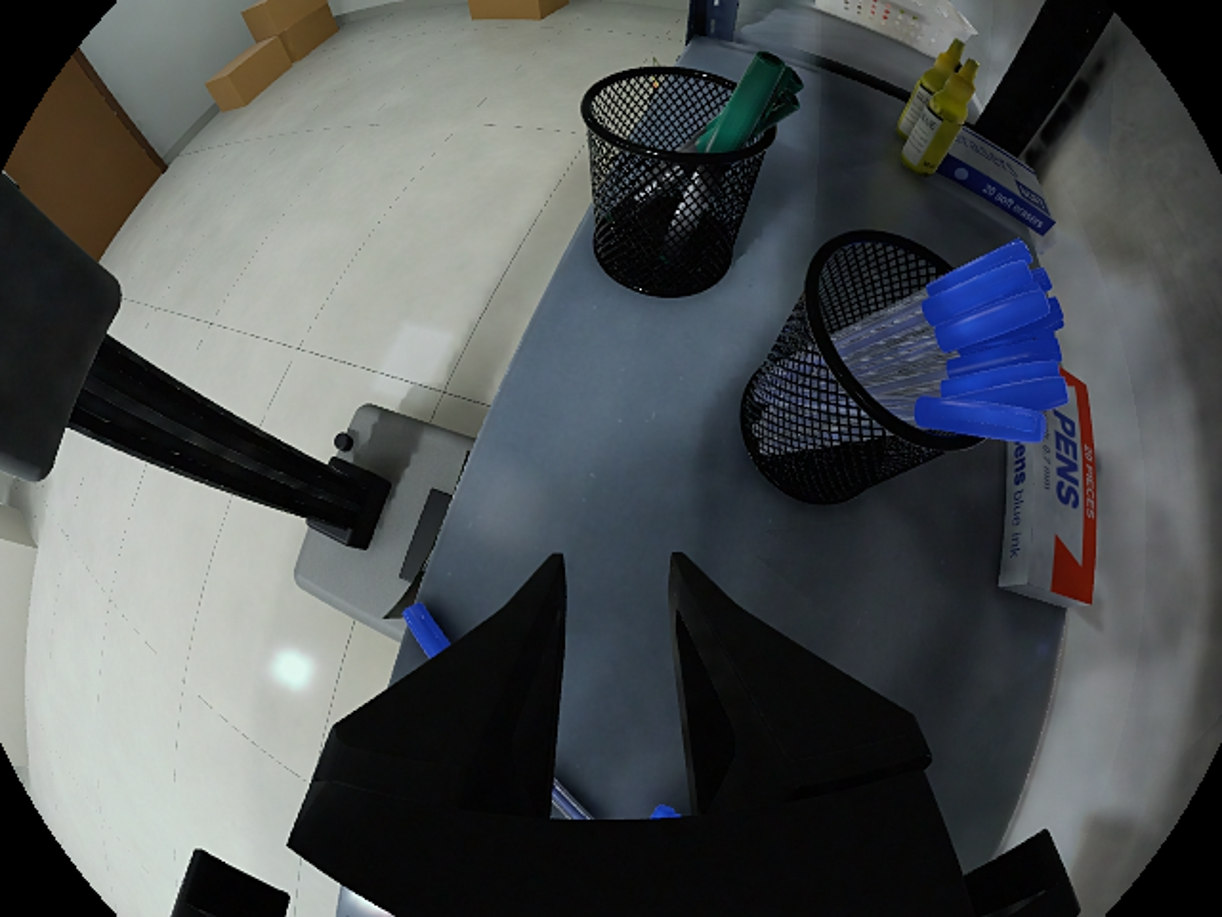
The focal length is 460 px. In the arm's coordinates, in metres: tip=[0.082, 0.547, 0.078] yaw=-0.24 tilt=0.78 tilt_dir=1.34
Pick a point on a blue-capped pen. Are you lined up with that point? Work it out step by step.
Blue-capped pen: at (865, 341)
Going straight down, the gripper lands at: (615, 580)
Offset right in the picture: about 0.101 m
Offset up in the picture: about 0.085 m
Picture right, in the arm's axes = (cos(yaw), sin(yaw)) = (cos(-0.24), sin(-0.24)) = (0.971, -0.238)
Picture up, in the arm's axes = (-sin(yaw), cos(yaw)) = (0.238, 0.971)
Move = offset right * picture right + offset up * picture up = 0.101 * (0.971, -0.238) + 0.085 * (0.238, 0.971) = (0.118, 0.058) m
Target = tip + move = (0.082, 0.547) + (0.118, 0.058) = (0.200, 0.605) m
Distance to move = sqrt(0.118^2 + 0.058^2) = 0.131 m
Lined up (within 0.02 m)? 0.131 >= 0.02, so no
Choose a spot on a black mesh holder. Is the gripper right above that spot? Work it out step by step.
Black mesh holder: at (619, 274)
Going straight down, the gripper lands at: (615, 580)
Offset right in the picture: about 0.004 m
Offset up in the picture: about 0.161 m
Picture right, in the arm's axes = (cos(yaw), sin(yaw)) = (cos(-0.24), sin(-0.24)) = (0.971, -0.238)
Picture up, in the arm's axes = (-sin(yaw), cos(yaw)) = (0.238, 0.971)
Move = offset right * picture right + offset up * picture up = 0.004 * (0.971, -0.238) + 0.161 * (0.238, 0.971) = (0.042, 0.155) m
Target = tip + move = (0.082, 0.547) + (0.042, 0.155) = (0.124, 0.702) m
Distance to move = sqrt(0.042^2 + 0.155^2) = 0.161 m
Lined up (within 0.02 m)? 0.161 >= 0.02, so no
